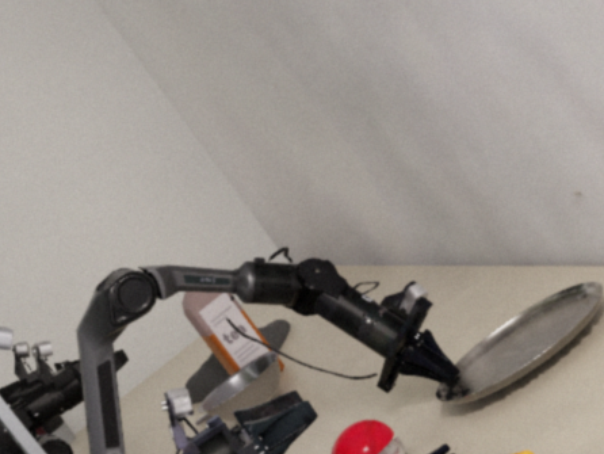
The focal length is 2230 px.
1. Need to know the nearer one: point column 297, row 96 or the silver metal plate seen at column 555, row 319.
The silver metal plate seen at column 555, row 319
2. Could you work out the distance between the silver metal plate seen at column 555, row 319 and point column 409, row 175, in cm?
71 centimeters
3. please estimate depth for point column 450, row 258
(in cm)
373 centimeters
4. Find the distance between point column 329, row 15 and the camera. (in cm)
341 centimeters
5. Which has more distance from the camera: point column 603, row 287 or point column 341, row 392?
Point column 341, row 392
6. What's the camera's distance to point column 409, row 175, in cm?
361 centimeters
7. How far off is point column 481, row 179 from whoever took this picture, in cm?
330 centimeters
